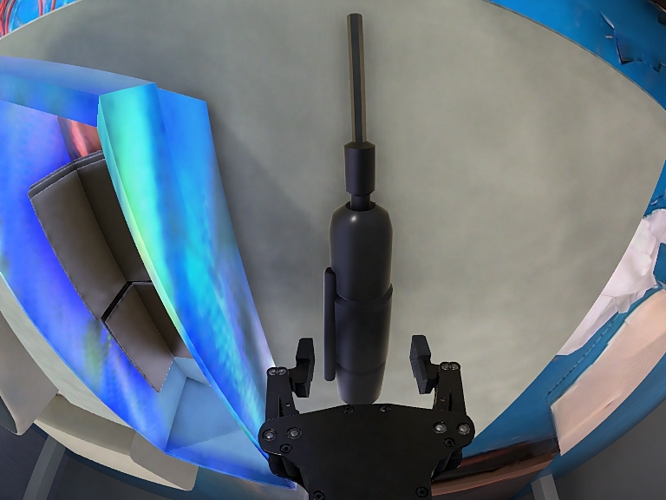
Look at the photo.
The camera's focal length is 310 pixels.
Camera-to-black power screwdriver at x=362, y=237 range, in mm? 132 mm
farther from camera: the spot at pixel x=402, y=58 than the spot at pixel x=446, y=312? Yes or no? no
distance from camera to the spot at pixel x=424, y=183, in mm? 147 mm
What's the range from the camera to the spot at pixel x=595, y=114, in mm? 115 mm
Guess how far the spot at pixel x=499, y=288 is from the lens. (in mm) 184 mm
How far away from the viewer does the spot at pixel x=169, y=373 sit, in mm? 225 mm
